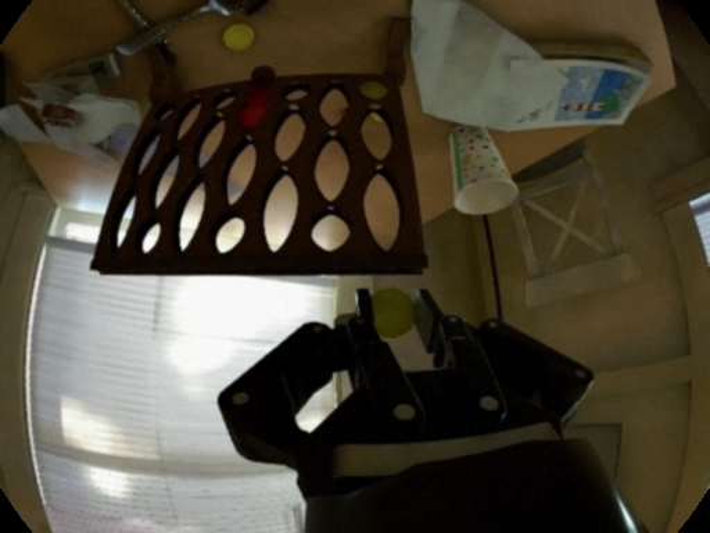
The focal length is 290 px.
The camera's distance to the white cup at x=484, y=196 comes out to 380 millimetres.
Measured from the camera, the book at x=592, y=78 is 200 millimetres away.
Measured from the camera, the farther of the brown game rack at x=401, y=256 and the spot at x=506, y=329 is the brown game rack at x=401, y=256.
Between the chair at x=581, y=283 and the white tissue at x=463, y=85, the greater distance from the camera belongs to the chair.
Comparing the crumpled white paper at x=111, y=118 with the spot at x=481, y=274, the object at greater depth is the spot at x=481, y=274.
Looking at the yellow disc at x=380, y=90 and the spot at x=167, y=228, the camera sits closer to the spot at x=167, y=228.
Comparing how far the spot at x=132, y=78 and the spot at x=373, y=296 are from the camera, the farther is the spot at x=132, y=78.
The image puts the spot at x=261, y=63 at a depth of 254 millimetres.
